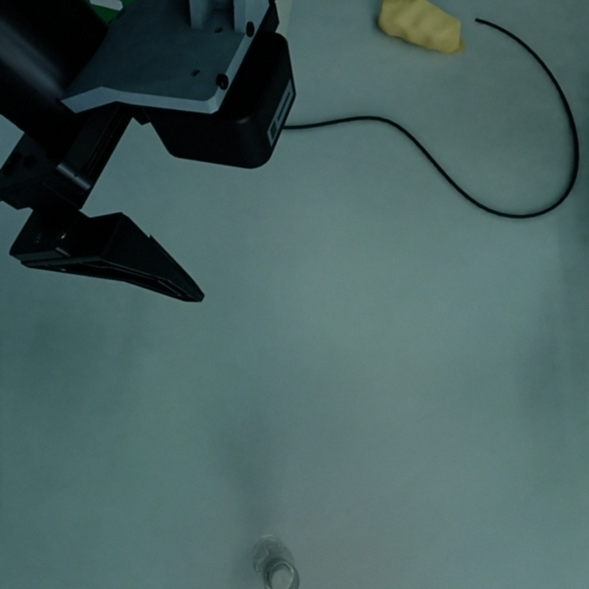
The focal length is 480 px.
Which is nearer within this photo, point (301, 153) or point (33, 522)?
point (33, 522)

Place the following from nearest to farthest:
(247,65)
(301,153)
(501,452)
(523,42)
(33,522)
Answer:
(247,65) < (33,522) < (501,452) < (301,153) < (523,42)

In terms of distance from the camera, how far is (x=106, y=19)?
1.686 ft

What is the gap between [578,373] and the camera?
1.702ft

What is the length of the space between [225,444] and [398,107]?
464 mm

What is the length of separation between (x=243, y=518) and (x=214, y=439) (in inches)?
2.90

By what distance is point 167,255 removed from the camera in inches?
8.53

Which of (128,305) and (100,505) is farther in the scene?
(128,305)

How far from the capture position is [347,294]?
516mm

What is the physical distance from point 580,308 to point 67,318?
556 millimetres

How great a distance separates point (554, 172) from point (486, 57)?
19.6 centimetres

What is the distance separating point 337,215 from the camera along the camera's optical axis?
549 millimetres

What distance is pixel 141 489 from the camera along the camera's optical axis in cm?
42.3

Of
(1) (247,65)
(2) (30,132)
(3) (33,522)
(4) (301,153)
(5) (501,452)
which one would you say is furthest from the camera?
(4) (301,153)

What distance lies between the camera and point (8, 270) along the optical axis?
18.79 inches

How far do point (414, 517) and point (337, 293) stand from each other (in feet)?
0.755

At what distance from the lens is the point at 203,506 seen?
42.5cm

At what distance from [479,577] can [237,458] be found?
0.244m

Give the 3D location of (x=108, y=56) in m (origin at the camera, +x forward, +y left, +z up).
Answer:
(0.167, 0.065, 0.083)

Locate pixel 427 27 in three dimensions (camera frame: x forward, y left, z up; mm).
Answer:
(632, -176, 353)

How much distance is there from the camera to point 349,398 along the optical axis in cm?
47.6

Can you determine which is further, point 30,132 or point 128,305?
point 128,305

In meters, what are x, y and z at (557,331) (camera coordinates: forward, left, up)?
(0.534, -0.294, -0.041)
